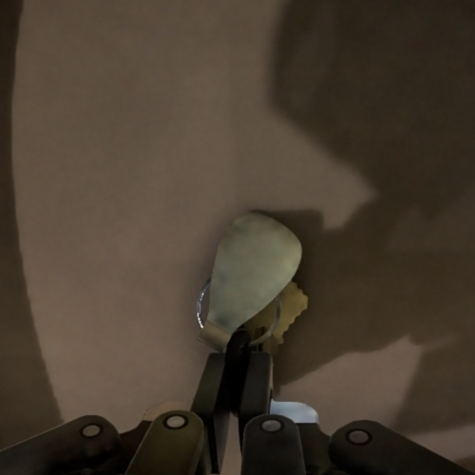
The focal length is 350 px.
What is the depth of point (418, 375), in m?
0.127
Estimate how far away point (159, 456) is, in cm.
6.0
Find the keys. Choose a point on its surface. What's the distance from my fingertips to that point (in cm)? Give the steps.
Where the fingertips would meet: at (240, 379), depth ≈ 11.8 cm
Keys: at (241, 278), depth ≈ 10.8 cm
Forward = object depth - fingertip depth = 10.8 - 11.8 = -1.0 cm
Right of the fingertips ≈ 0.1 cm
Down from the fingertips ≈ -3.4 cm
Distance = √(forward² + right² + down²) = √((-1.0)² + 0.1² + (-3.4)²) = 3.5 cm
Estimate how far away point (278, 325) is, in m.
0.117
